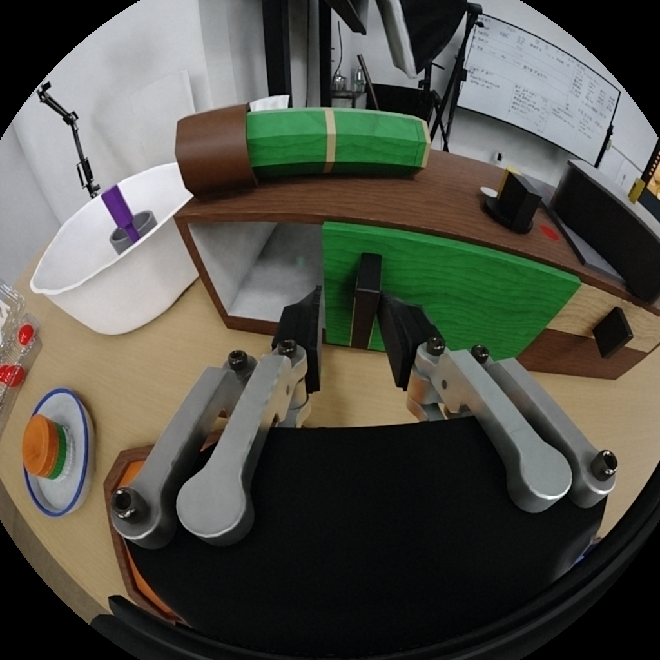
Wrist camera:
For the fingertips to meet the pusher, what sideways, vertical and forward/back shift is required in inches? Left: 7.7 inches; up: 2.5 inches; forward: 2.7 inches
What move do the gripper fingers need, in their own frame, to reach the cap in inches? Left: 2.4 inches; up: 2.6 inches; forward: 0.3 inches
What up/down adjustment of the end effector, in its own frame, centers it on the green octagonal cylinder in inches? Up: 3.0 inches
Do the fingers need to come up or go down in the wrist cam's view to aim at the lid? Up
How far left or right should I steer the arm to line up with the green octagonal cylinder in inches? Right: 0.3 inches
